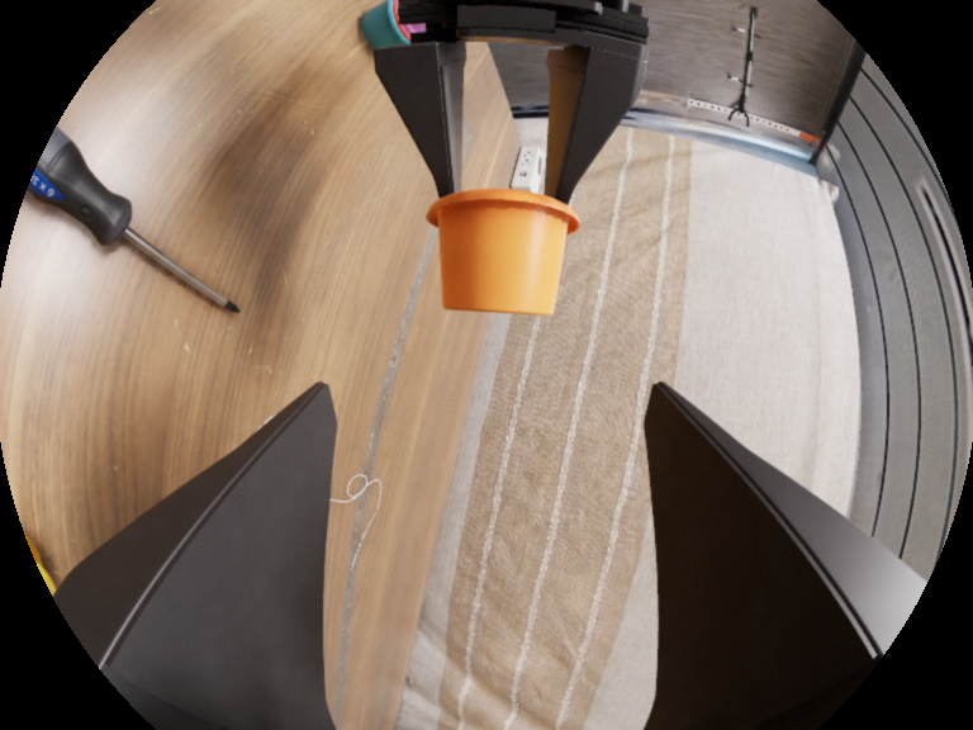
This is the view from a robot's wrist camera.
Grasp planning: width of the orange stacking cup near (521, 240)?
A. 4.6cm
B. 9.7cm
A
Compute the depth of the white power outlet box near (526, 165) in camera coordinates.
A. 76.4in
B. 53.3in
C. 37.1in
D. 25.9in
D
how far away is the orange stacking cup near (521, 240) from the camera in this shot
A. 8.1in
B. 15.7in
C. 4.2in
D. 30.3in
C
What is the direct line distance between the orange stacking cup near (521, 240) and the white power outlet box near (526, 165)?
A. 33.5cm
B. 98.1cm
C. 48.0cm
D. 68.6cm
D
